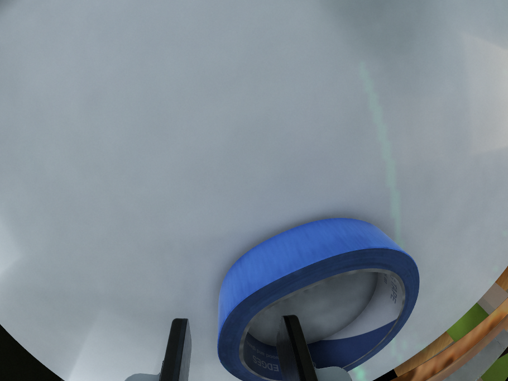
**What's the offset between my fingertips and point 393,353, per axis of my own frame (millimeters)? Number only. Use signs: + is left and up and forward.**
[-141, -91, 13]

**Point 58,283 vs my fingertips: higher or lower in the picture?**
higher

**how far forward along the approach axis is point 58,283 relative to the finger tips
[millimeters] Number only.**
14

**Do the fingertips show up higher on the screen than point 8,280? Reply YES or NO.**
NO

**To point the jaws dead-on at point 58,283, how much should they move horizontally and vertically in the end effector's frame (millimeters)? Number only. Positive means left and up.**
[96, 4]

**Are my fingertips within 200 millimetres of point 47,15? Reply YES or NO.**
YES

